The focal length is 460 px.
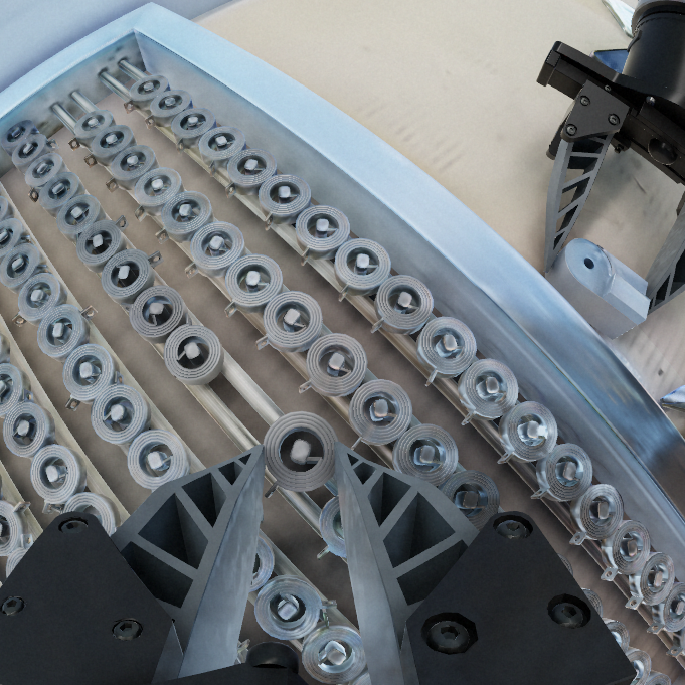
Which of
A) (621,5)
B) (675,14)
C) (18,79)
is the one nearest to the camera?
(675,14)

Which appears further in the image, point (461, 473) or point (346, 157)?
point (346, 157)

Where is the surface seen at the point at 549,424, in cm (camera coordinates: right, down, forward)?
(7.6, 2.9, 15.4)

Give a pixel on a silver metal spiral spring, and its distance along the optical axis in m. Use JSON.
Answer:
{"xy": [62, 182], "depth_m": 0.177}

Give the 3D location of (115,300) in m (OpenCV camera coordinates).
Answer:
(-0.088, -0.017, 0.161)

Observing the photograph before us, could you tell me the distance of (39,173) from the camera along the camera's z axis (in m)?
0.176

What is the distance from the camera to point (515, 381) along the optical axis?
0.158 meters

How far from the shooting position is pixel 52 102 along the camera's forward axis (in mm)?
199

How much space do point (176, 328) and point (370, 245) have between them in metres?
0.078

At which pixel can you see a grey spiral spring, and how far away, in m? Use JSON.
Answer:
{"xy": [299, 453], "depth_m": 0.115}

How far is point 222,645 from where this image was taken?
5.9 centimetres

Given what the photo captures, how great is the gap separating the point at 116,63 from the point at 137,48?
1.6 centimetres

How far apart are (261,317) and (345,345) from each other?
0.034 m

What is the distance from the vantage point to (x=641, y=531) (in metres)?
0.142

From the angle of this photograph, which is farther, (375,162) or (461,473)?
(375,162)

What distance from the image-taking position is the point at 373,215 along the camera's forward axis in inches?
7.05

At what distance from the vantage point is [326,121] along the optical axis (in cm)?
18.0

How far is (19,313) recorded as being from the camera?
0.152m

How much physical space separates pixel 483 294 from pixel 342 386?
0.198 feet
